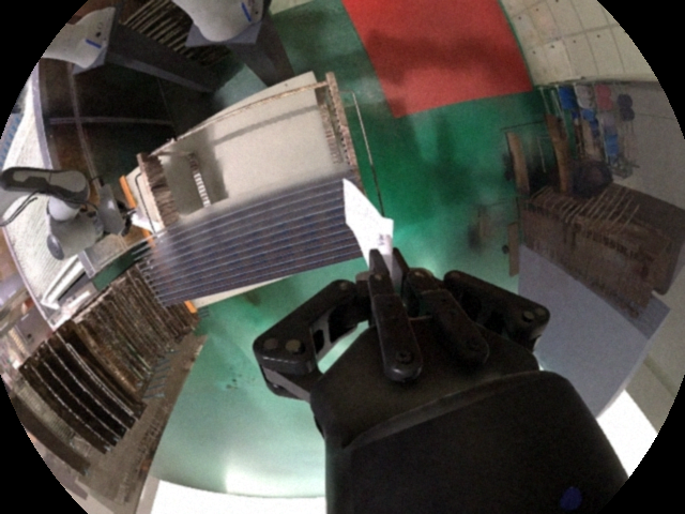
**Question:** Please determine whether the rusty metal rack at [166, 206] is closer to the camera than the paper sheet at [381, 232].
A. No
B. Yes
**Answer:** A

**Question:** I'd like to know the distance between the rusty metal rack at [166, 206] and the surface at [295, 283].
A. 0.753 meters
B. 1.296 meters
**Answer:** B

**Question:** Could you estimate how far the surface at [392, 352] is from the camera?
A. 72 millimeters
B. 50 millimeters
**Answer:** A

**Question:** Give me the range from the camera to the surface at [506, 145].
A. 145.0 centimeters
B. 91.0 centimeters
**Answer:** A

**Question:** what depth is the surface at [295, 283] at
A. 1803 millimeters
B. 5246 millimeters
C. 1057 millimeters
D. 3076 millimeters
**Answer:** A

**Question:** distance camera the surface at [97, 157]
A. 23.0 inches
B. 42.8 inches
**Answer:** A

